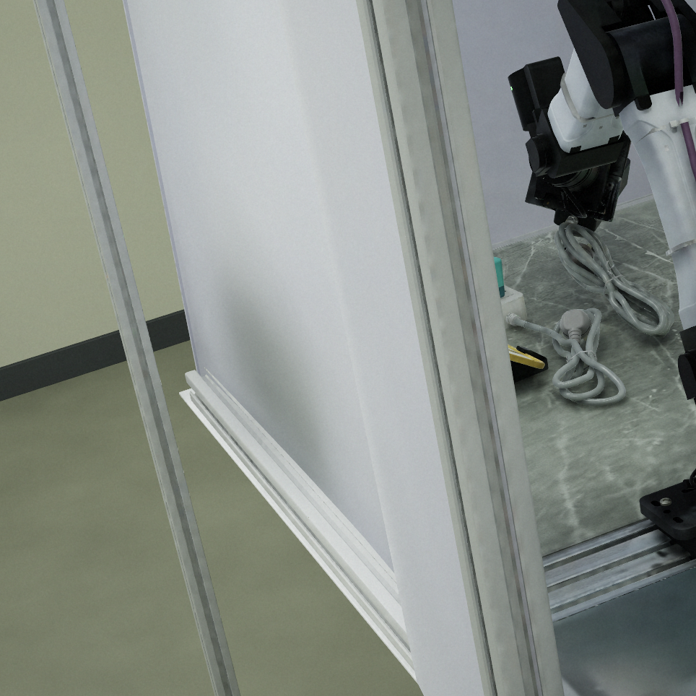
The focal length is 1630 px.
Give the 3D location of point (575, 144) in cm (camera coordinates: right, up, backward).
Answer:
(21.9, 19.6, -156.3)

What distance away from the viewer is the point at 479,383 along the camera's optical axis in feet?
3.08

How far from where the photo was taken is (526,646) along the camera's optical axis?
1.01 metres

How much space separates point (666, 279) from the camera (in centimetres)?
188.5

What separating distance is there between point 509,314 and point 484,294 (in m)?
0.93

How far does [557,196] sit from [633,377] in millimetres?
237

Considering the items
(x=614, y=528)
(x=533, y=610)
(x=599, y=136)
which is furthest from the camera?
(x=599, y=136)

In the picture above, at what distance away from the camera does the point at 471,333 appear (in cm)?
92.7

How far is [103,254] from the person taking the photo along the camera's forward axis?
6.343 feet

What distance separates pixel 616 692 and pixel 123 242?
0.96 m

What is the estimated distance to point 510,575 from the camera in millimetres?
990

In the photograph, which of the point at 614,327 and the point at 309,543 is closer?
the point at 309,543

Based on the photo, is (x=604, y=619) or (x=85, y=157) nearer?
(x=604, y=619)

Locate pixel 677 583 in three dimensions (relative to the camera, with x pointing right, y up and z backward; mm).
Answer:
(263, -188, -1298)

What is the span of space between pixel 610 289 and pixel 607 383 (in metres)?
0.14

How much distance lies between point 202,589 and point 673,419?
798mm

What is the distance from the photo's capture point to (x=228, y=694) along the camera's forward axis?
2195 mm

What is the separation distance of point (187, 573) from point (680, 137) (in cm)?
101.7

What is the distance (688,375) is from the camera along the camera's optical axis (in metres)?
1.34

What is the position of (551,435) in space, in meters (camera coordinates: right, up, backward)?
(0.198, -0.085, -1.581)

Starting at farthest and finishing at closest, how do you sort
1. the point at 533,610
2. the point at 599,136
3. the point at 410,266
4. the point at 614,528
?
the point at 599,136 > the point at 614,528 > the point at 533,610 > the point at 410,266

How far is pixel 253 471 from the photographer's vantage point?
1775 millimetres

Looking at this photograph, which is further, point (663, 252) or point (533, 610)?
point (663, 252)
